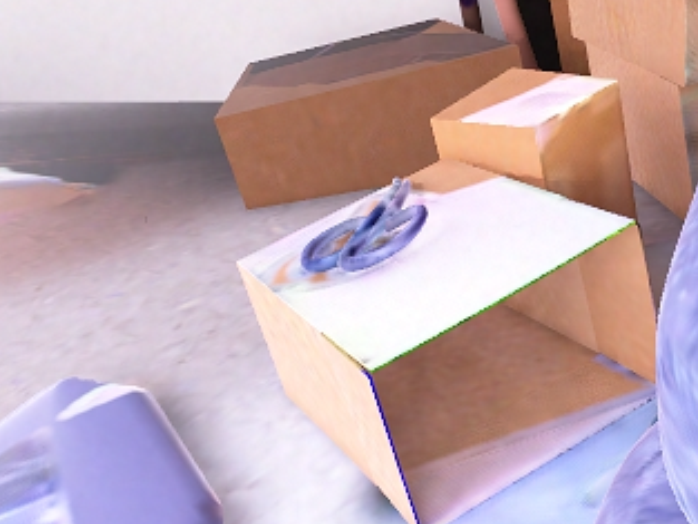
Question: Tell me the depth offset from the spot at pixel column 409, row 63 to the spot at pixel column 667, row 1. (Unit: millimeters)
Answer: -476 mm

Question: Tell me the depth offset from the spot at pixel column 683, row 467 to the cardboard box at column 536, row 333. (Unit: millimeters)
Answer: 680 mm

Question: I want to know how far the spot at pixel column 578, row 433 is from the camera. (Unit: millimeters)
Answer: 922 mm

